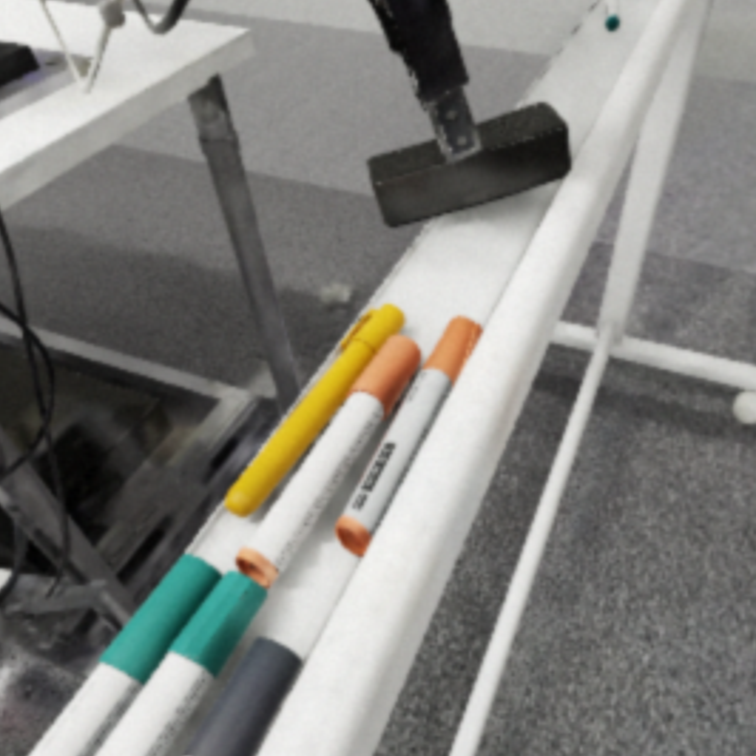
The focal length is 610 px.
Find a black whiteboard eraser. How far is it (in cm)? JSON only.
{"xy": [518, 157], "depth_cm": 37.3}
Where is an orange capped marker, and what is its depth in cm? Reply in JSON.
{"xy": [282, 538], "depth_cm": 23.3}
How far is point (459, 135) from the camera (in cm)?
34.0
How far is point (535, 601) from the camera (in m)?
1.07
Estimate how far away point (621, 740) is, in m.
0.93
